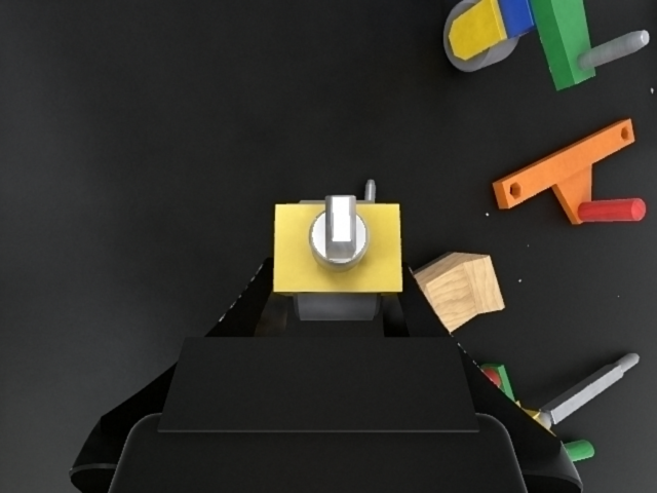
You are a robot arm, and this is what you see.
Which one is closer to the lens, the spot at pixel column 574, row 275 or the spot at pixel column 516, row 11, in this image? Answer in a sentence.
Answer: The spot at pixel column 516, row 11 is nearer.
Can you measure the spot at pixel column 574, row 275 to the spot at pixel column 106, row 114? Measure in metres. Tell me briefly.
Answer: Around 0.353 m, point to point.
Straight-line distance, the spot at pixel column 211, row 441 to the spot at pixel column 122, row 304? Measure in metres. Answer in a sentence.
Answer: I'd say 0.148 m.
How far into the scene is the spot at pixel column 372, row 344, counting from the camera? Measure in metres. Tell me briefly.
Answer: Somewhere near 0.065 m.
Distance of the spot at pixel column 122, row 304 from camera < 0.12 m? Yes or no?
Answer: no
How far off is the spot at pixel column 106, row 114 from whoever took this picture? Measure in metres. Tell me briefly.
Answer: About 0.172 m.
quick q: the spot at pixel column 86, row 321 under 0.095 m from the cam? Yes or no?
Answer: no
